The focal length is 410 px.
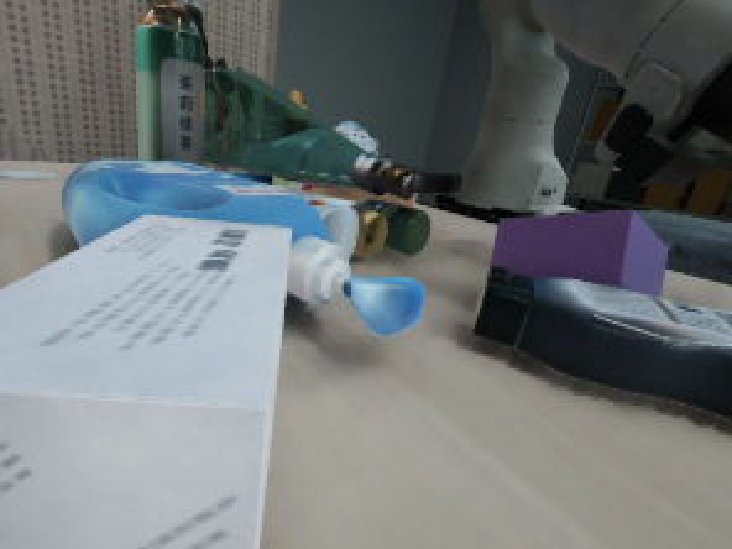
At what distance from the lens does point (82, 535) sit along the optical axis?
0.060m

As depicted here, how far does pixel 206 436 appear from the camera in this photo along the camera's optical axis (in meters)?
0.058

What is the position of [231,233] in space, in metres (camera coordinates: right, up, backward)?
(-0.054, 0.015, -0.150)

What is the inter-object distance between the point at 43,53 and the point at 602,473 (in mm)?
1087

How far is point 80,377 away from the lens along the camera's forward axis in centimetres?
5.5

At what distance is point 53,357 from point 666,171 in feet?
1.251

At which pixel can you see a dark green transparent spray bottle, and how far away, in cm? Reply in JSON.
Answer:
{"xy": [255, 137], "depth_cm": 37.4}

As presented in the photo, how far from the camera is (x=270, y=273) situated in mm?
114

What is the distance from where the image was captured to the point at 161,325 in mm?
75

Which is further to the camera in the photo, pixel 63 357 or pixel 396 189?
pixel 396 189

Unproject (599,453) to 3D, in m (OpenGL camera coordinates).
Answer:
(0.079, -0.065, -0.159)

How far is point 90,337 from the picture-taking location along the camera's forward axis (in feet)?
0.216

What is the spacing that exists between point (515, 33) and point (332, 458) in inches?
30.01

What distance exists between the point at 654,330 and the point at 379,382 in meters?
0.114

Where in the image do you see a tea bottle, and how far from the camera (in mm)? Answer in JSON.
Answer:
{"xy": [176, 43], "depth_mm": 333}

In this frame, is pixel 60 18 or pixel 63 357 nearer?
pixel 63 357

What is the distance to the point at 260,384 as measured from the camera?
6.3 cm

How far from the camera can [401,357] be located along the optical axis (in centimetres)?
19.9

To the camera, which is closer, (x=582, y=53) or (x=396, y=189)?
(x=396, y=189)

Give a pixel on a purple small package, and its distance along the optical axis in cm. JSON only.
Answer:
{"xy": [562, 253], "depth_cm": 24.3}

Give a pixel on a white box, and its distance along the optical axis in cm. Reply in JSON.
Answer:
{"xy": [65, 456], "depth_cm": 5.5}
